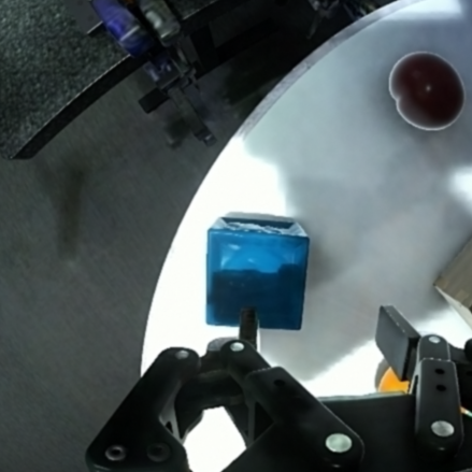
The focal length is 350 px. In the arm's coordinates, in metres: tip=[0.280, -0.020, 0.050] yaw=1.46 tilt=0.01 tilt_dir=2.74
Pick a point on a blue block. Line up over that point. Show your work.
Blue block: at (253, 255)
Where the gripper would land: (297, 276)
Gap right in the picture ≈ -0.032 m
Gap up in the picture ≈ 0.028 m
Picture right, in the arm's axes = (cos(yaw), sin(yaw)) = (cos(1.46), sin(1.46)) = (0.111, 0.994)
Picture up, in the arm's axes = (-sin(yaw), cos(yaw)) = (-0.994, 0.111)
Move = gap right · picture right + gap up · picture up = -0.032 · (0.111, 0.994) + 0.028 · (-0.994, 0.111) = (-0.031, -0.029) m
Goal = tip + move = (0.280, -0.020) + (-0.031, -0.029) = (0.249, -0.049) m
Length of the move = √((-0.031)² + (-0.029)²) = 0.042 m
Lined up to begin with (within 0.02 m)? 0.042 ≥ 0.02, so no
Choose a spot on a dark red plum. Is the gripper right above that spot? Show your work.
Dark red plum: at (438, 82)
Where the gripper would land: (297, 276)
Gap right in the picture ≈ 0.073 m
Gap up in the picture ≈ 0.131 m
Picture right, in the arm's axes = (cos(yaw), sin(yaw)) = (cos(1.46), sin(1.46)) = (0.111, 0.994)
Picture up, in the arm's axes = (-sin(yaw), cos(yaw)) = (-0.994, 0.111)
Move = gap right · picture right + gap up · picture up = 0.073 · (0.111, 0.994) + 0.131 · (-0.994, 0.111) = (-0.122, 0.087) m
Goal = tip + move = (0.280, -0.020) + (-0.122, 0.087) = (0.158, 0.067) m
Length of the move = √((-0.122)² + 0.087²) = 0.150 m
Lined up (within 0.02 m)? 0.150 ≥ 0.02, so no
